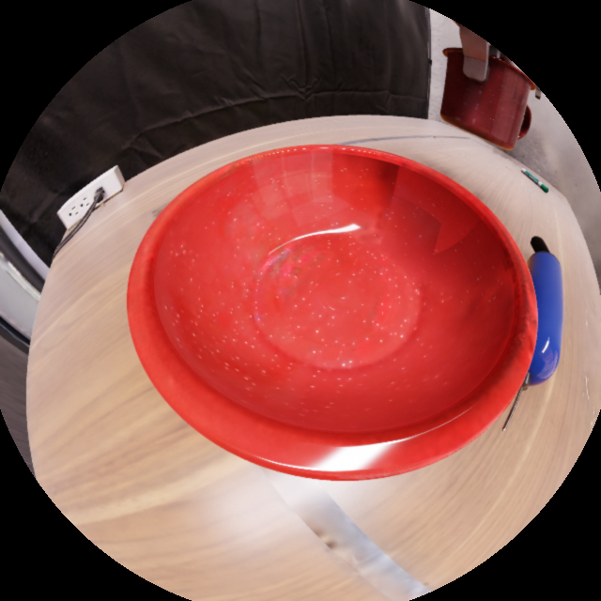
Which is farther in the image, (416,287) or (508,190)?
(508,190)

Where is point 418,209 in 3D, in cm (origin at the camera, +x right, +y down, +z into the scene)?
(7.2, -5.5, 11.3)

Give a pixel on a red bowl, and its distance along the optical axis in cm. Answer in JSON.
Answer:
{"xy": [330, 298], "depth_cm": 11.3}

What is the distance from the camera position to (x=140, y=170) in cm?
31.8

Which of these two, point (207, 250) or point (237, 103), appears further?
point (237, 103)

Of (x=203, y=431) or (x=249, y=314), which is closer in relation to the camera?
(x=203, y=431)

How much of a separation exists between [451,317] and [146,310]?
117mm

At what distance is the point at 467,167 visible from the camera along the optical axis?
10.17 inches

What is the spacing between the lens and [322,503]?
6.0 centimetres

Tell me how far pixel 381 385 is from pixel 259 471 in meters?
0.06

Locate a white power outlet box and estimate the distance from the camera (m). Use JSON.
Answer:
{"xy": [79, 207], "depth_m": 0.223}

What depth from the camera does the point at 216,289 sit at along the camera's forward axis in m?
0.10

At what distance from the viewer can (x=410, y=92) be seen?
0.55 metres

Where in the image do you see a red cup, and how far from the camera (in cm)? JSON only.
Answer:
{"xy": [458, 107], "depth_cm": 9.8}

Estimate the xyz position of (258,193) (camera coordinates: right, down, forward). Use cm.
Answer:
(-2.6, -6.6, 12.3)

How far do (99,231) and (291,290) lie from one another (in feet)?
0.95

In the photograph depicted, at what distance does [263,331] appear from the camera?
4.06 inches

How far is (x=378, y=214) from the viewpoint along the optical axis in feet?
0.43

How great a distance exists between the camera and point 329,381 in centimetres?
8.3

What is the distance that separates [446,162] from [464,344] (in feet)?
1.17
